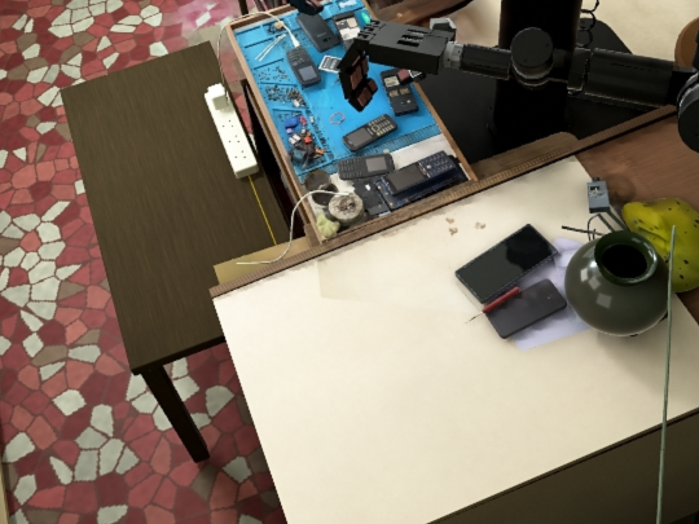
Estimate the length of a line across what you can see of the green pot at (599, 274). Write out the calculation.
Actual size ≈ 16.3 cm
Edge pixels: (616, 230), (616, 334)
Apparent size = 334 - 230 = 104 px
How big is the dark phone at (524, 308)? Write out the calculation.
Actual size ≈ 13.0 cm
Edge pixels: (492, 325), (559, 291)
Apparent size = √((559 - 492)² + (325 - 291)²) = 75 px
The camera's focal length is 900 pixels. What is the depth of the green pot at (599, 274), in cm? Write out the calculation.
Depth = focal length × actual size / apparent size = 900 × 16.3 / 104 = 141.1 cm
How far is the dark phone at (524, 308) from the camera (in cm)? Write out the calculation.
Depth = focal length × actual size / apparent size = 900 × 13.0 / 75 = 156.0 cm
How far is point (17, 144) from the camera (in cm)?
292.2
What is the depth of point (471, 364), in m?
1.49
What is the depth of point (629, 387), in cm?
142.6
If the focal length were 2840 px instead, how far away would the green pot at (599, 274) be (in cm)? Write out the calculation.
Depth = focal length × actual size / apparent size = 2840 × 16.3 / 104 = 445.1 cm
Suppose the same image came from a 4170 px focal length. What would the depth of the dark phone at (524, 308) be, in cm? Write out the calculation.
Depth = focal length × actual size / apparent size = 4170 × 13.0 / 75 = 722.8 cm
